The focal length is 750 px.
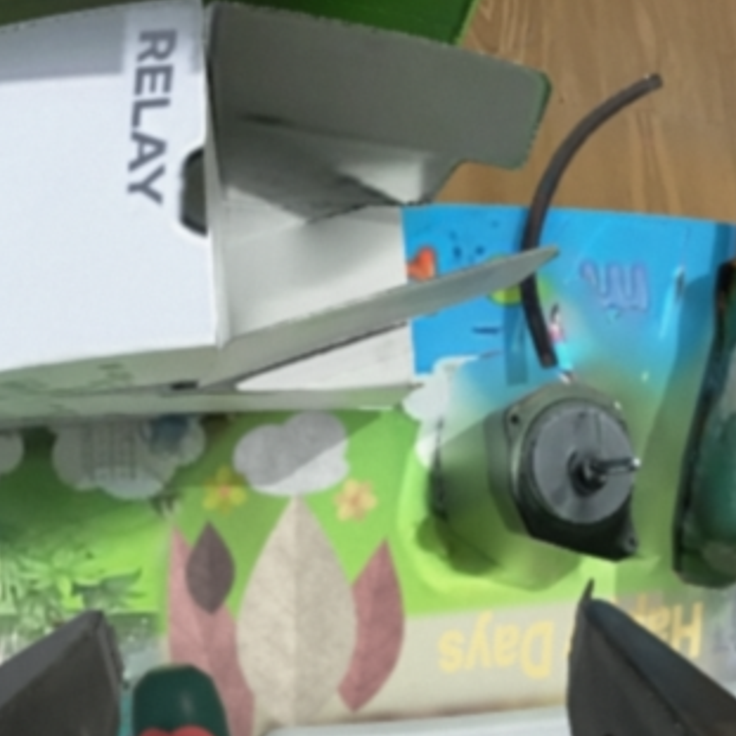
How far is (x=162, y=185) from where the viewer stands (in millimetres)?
139

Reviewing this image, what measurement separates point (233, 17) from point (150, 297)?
2.41 inches

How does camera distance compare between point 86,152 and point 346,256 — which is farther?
point 346,256

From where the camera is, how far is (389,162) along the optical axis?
0.561 ft

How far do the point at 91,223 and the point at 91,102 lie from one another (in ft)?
0.09

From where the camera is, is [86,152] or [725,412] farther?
[725,412]

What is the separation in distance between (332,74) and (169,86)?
0.03 meters

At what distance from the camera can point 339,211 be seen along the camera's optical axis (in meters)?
0.18

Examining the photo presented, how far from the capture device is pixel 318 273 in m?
0.18

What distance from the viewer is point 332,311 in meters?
0.14

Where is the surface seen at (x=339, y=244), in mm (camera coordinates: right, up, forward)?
(-7, 30, 184)

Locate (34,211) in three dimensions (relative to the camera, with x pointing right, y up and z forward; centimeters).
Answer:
(-6.4, 3.2, 13.5)

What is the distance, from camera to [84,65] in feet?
0.46

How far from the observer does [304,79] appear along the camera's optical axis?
15.5cm

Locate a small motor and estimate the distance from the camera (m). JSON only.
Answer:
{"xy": [559, 500], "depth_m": 0.202}

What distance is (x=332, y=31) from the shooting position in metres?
0.15

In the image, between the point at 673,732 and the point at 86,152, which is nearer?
the point at 673,732

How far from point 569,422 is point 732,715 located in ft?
0.50
